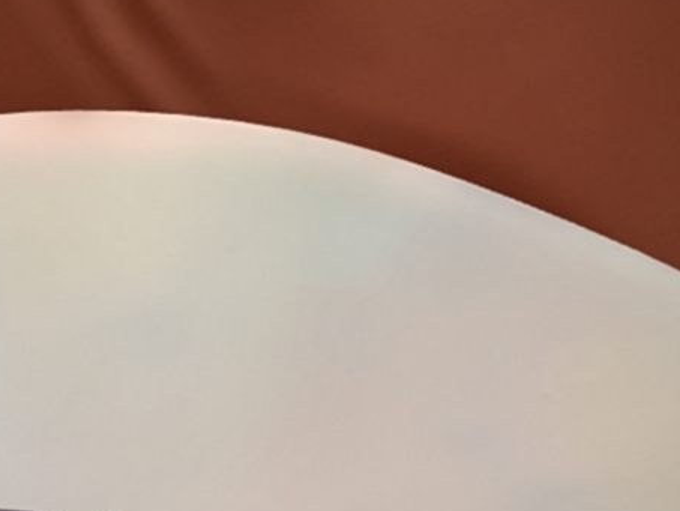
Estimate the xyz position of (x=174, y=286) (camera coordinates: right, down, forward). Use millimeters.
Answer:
(-15, 3, 68)

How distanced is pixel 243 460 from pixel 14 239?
0.035m

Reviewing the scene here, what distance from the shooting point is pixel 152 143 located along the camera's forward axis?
5.5 centimetres

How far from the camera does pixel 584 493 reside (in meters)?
0.083

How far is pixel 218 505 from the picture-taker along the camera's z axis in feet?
0.285

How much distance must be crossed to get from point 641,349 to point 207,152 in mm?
38

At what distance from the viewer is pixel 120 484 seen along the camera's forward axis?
0.276 feet

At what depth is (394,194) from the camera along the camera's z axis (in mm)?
68

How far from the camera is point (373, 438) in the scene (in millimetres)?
84

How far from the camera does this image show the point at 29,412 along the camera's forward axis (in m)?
0.078

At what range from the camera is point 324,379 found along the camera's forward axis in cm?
8.1

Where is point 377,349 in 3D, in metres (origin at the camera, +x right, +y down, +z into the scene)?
(0.003, 0.009, 0.079)

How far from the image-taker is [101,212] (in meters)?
0.061

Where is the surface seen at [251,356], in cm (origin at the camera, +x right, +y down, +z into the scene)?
(-0.9, 1.0, 7.7)

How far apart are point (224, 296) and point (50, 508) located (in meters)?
0.035
